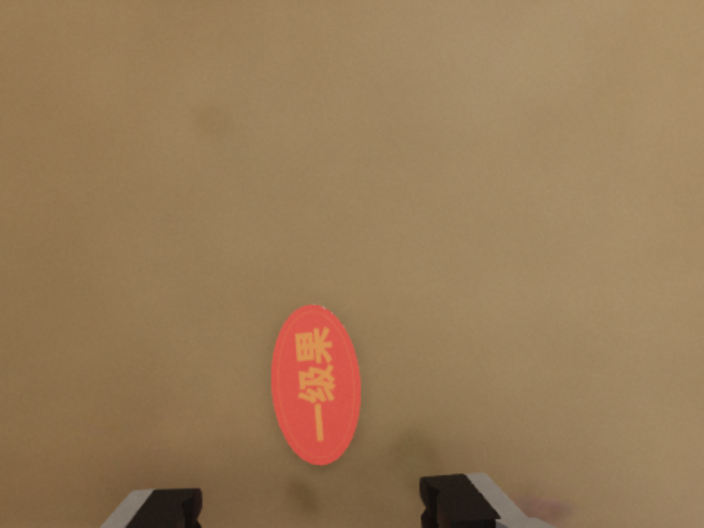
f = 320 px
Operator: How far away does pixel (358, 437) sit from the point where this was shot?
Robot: I'd say 124 millimeters.
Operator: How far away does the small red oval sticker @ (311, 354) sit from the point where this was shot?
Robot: I'd say 122 millimeters.
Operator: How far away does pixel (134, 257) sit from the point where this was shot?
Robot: I'd say 115 millimeters.
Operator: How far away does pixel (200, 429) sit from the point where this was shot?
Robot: I'd say 115 millimeters.
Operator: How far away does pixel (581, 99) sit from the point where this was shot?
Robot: I'd say 147 millimeters.
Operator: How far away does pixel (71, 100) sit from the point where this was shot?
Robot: I'd say 115 millimeters.
